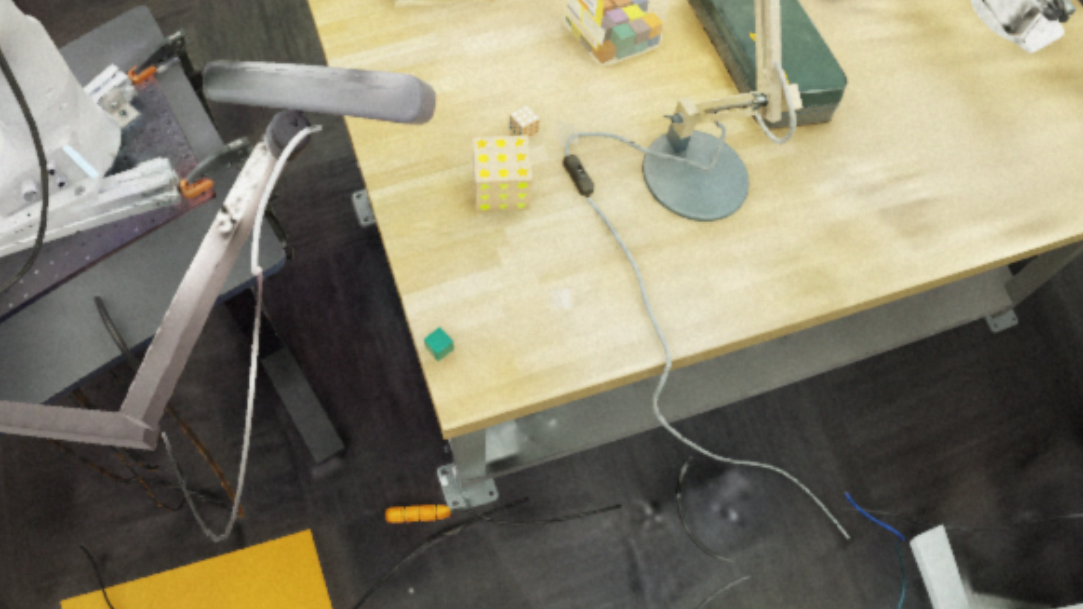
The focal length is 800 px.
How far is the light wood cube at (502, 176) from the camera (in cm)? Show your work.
Physical size ≈ 9.5 cm
Opposite edges: (501, 136), (504, 210)
Size in the image = √((504 − 501)² + (210 − 136)²) = 74 px
Distance = focal length × physical size / size in the image = 800 × 9.5 / 74 = 102.7 cm
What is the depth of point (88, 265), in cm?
96.3
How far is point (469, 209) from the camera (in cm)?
100.1
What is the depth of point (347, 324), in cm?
175.0
